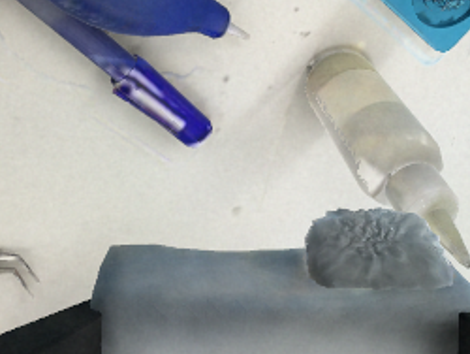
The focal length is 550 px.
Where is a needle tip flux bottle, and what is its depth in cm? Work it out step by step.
Position in the image: (369, 108)
Edge pixels: (377, 201), (439, 149)
Apparent size = √((439 − 377)² + (201 − 149)²) = 81 px
True size ≈ 3.0 cm
Depth = focal length × true size / apparent size = 550 × 3.0 / 81 = 20.4 cm
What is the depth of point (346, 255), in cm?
6.2
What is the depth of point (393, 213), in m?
0.065
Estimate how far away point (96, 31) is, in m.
0.202
